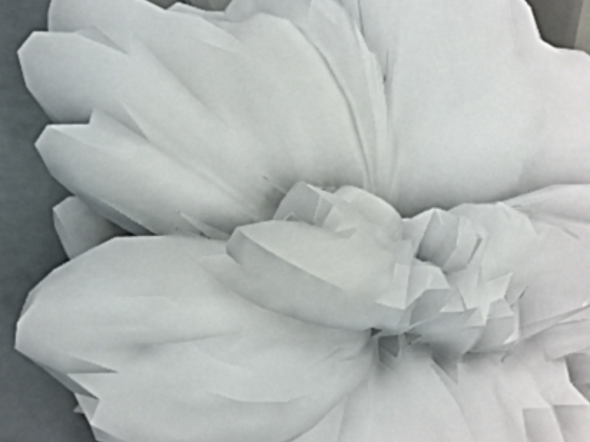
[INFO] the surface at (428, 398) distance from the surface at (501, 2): 4.4 cm.
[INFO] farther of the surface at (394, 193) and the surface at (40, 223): The surface at (40, 223).
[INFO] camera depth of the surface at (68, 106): 17.2 cm.
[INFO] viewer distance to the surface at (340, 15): 17.0 cm.
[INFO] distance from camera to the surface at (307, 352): 15.7 cm.
